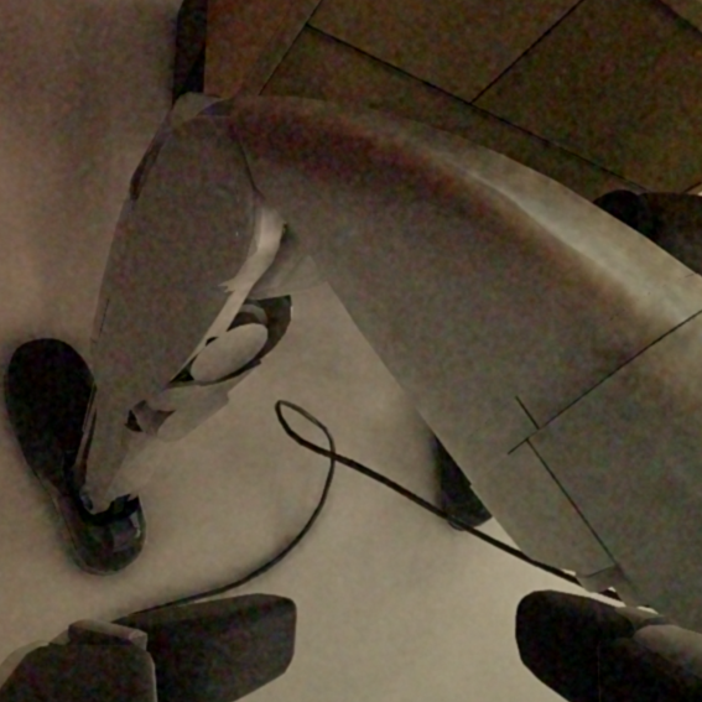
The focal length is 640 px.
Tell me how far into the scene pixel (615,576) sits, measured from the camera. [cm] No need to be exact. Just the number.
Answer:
19
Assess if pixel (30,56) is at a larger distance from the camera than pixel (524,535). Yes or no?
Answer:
Yes
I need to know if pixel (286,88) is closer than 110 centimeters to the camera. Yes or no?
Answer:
Yes
